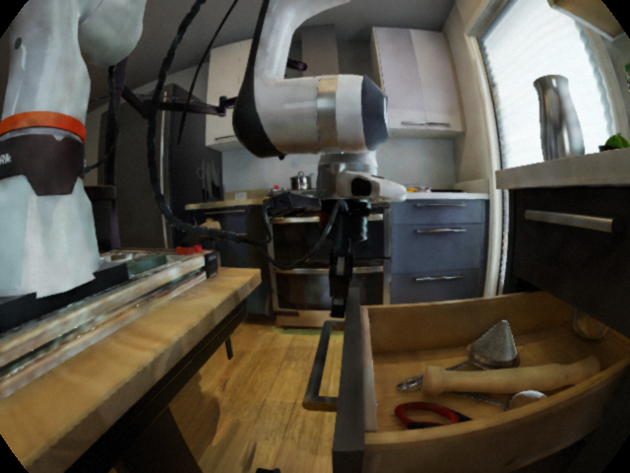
<question>Please give distance of the drawer seen at [455, 247] from point [558, 205]. Measure in centimeters. Write numbers in words.</question>
<answer>One hundred thirty-six centimetres.</answer>
<question>Which object lies further away from the lens, the shiny metal container seen at [563, 112] or point [175, 163]?</question>
<answer>Point [175, 163].</answer>
<question>how far away is the shiny metal container seen at [563, 112] from the wooden rolling pin seen at [528, 374]
Measure in centimeters. Write numbers in words.</question>
<answer>Thirty-nine centimetres.</answer>
<question>Is the drawer seen at [455, 247] nearer the camera than the wooden rolling pin seen at [528, 374], or is it the reverse?</question>
<answer>The wooden rolling pin.</answer>
<question>how far is point [175, 163] from point [414, 350] in real life
Measure in centimeters. Write numbers in words.</question>
<answer>One hundred seventy-two centimetres.</answer>
<question>Work out which of point [529, 170] and point [414, 350] is closer to the camera.</question>
<answer>Point [529, 170].</answer>
